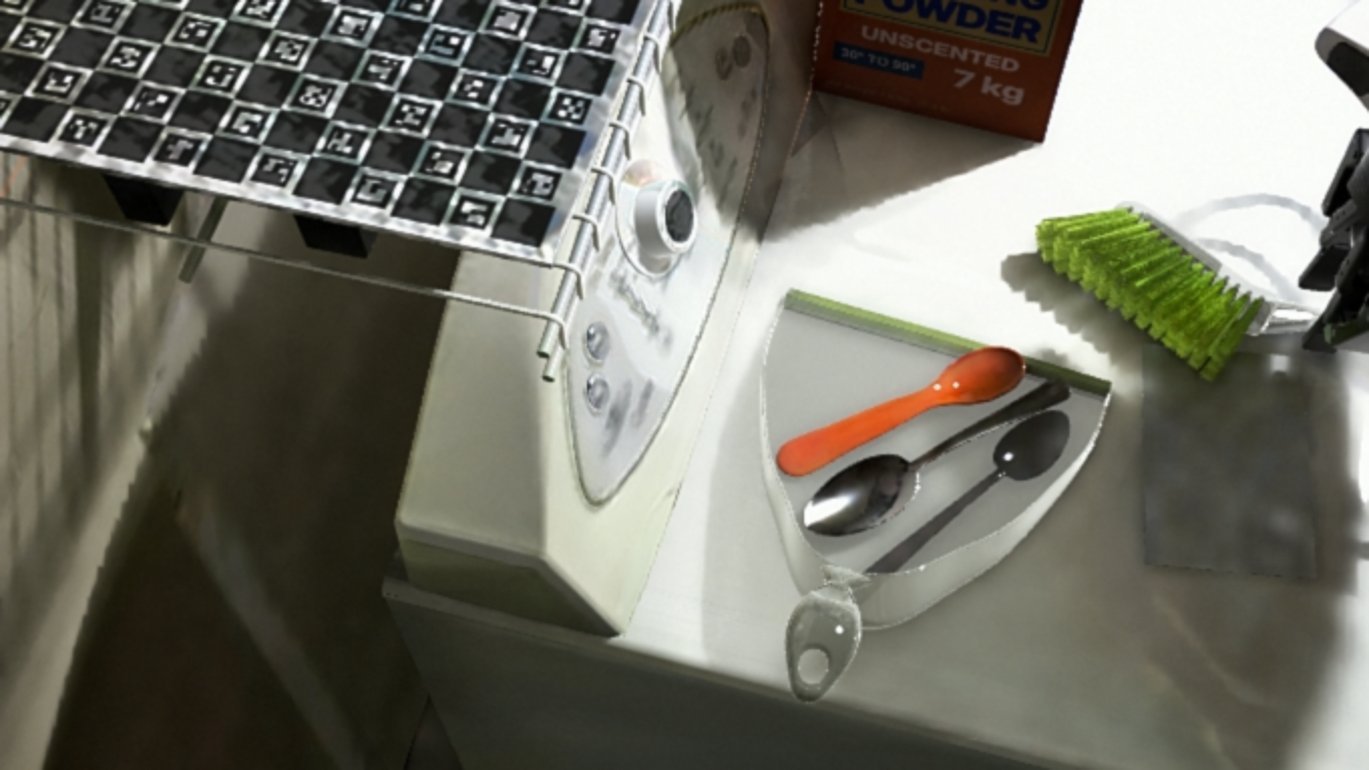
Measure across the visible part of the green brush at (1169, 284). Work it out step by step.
Real size ≈ 6.4 cm
Edges: (1142, 329), (1195, 241)
Apparent size = √((1195 − 1142)² + (329 − 241)²) = 103 px
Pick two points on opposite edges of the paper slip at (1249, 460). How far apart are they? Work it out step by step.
Real size ≈ 9.9 cm
Edges: (1143, 462), (1308, 460)
Apparent size = √((1308 − 1143)² + (462 − 460)²) = 165 px
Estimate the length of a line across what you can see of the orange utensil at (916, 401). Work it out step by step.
Real size ≈ 16.4 cm
Edges: (776, 459), (1022, 359)
Apparent size = √((1022 − 776)² + (459 − 359)²) = 266 px
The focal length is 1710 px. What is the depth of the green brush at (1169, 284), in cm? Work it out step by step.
Distance from the camera = focal length × real size / apparent size = 1710 × 6.4 / 103 = 106.3 cm
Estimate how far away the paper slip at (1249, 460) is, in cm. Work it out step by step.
Distance from the camera = focal length × real size / apparent size = 1710 × 9.9 / 165 = 102.6 cm
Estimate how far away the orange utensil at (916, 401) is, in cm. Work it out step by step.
Distance from the camera = focal length × real size / apparent size = 1710 × 16.4 / 266 = 105.4 cm
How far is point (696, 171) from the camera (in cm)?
101.9
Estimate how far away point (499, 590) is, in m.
0.938
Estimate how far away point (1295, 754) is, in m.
0.936
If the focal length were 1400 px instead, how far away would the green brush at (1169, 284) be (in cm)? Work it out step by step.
Distance from the camera = focal length × real size / apparent size = 1400 × 6.4 / 103 = 87.0 cm
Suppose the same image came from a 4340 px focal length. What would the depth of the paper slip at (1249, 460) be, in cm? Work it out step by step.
Distance from the camera = focal length × real size / apparent size = 4340 × 9.9 / 165 = 260.4 cm
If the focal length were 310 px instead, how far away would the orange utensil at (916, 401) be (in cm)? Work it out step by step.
Distance from the camera = focal length × real size / apparent size = 310 × 16.4 / 266 = 19.1 cm
